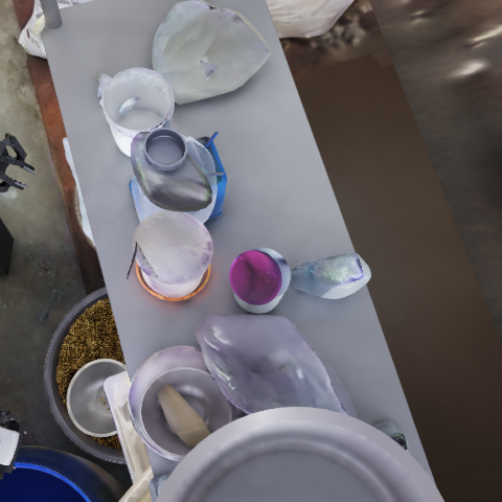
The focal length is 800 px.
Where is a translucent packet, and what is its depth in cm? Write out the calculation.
Position in the image: (347, 271)
Edge pixels: (292, 285), (370, 269)
Size in pixels = √((370 - 292)² + (285 - 269)²) = 80 px
Actual size ≈ 16.1 cm
Distance = focal length × actual size / size in pixels = 800 × 16.1 / 80 = 161.0 cm
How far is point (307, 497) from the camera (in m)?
1.407
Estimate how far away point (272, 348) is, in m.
1.505
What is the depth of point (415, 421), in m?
2.655
